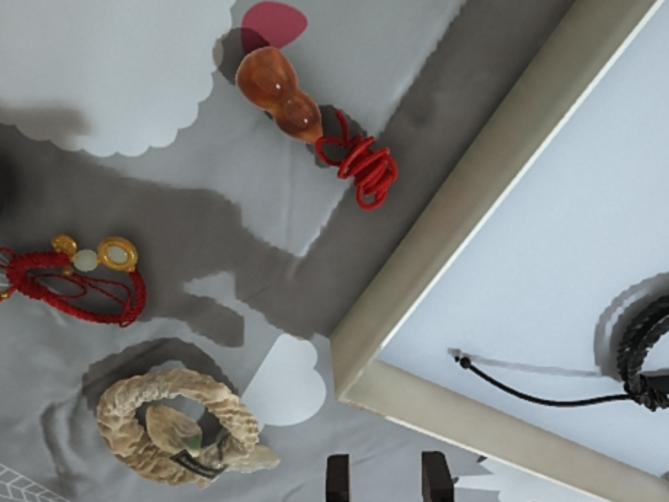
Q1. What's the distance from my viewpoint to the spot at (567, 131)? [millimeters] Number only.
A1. 161

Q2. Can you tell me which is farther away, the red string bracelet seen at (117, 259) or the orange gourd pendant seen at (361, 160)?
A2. red string bracelet

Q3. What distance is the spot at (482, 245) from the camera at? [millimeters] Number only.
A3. 183

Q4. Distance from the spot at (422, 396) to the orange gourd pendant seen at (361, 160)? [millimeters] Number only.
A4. 112

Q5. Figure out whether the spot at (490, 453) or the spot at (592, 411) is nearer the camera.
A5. spot at (490, 453)

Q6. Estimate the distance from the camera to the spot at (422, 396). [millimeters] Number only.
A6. 204

